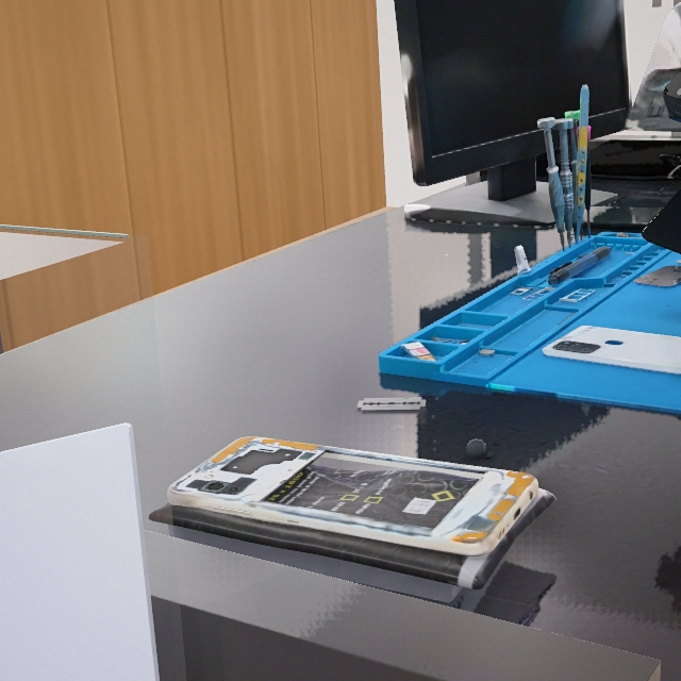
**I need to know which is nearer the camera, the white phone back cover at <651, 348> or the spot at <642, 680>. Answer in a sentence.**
Comparing the white phone back cover at <651, 348> with the spot at <642, 680>, the nearer to the camera is the spot at <642, 680>.

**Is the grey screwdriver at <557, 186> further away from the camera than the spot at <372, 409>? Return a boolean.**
True

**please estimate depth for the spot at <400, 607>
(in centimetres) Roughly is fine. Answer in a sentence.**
The spot at <400, 607> lies at roughly 41 centimetres from the camera.

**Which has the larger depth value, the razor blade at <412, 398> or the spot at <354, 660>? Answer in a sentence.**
Between the razor blade at <412, 398> and the spot at <354, 660>, the one lying at greater depth is the razor blade at <412, 398>.

